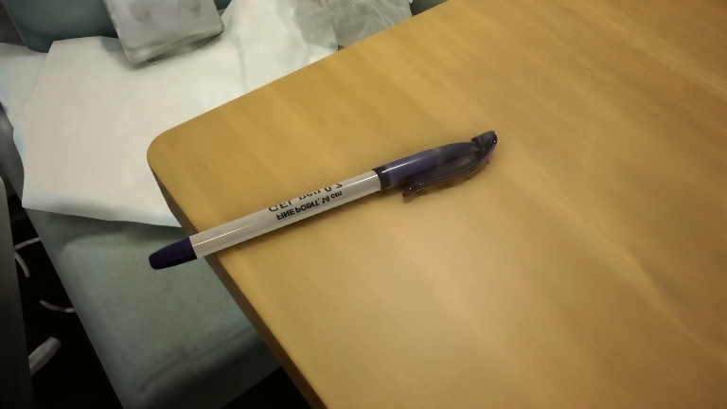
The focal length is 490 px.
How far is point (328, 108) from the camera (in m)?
0.221
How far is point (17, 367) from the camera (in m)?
0.108
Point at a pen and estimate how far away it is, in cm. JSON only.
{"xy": [178, 253], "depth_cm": 16.6}
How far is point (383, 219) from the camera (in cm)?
18.8
